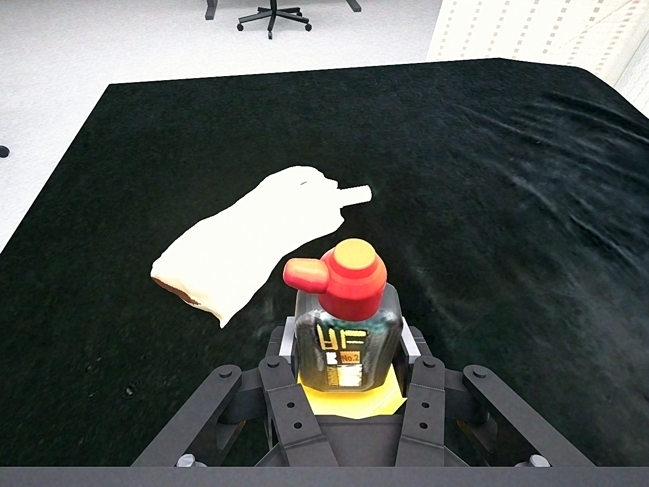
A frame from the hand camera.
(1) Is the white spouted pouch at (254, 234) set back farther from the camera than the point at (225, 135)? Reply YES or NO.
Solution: NO.
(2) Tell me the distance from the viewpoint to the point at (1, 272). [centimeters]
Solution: 32.2 centimeters.
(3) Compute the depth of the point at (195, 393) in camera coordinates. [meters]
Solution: 0.128 meters.
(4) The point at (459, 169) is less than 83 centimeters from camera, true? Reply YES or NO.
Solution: YES.
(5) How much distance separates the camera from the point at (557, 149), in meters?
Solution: 0.448 meters.
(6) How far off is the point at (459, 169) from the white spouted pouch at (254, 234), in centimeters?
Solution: 25.9 centimeters.
